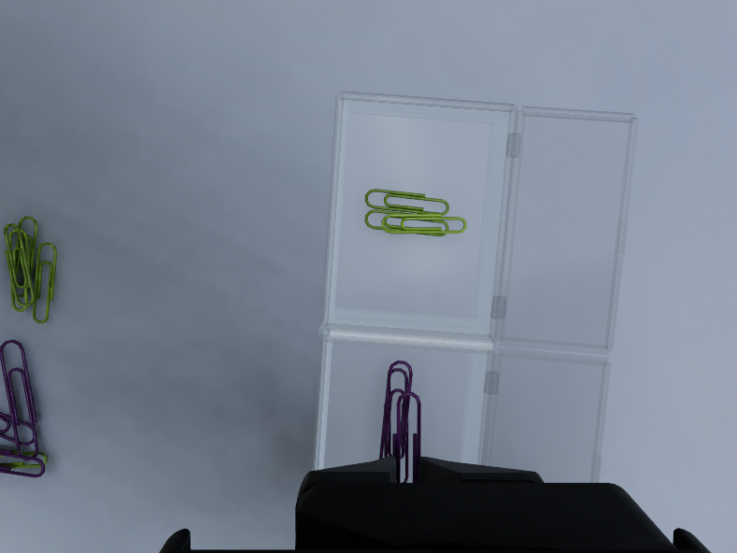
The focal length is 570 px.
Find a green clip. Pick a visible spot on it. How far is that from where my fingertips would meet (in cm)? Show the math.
Where the fingertips would meet: pixel (406, 475), depth ≈ 19.7 cm
Green clip: pixel (405, 207), depth ≈ 21.9 cm
Forward = object depth − fingertip depth = 21.9 − 19.7 = 2.2 cm
Right of the fingertips ≈ 0.1 cm
Down from the fingertips ≈ -9.4 cm
Total distance = √(forward² + right² + down²) = √(2.2² + 0.1² + (-9.4)²) = 9.7 cm
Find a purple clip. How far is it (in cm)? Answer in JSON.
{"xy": [395, 448], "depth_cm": 19.5}
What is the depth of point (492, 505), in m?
0.116
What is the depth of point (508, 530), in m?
0.108
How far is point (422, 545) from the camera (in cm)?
10.4
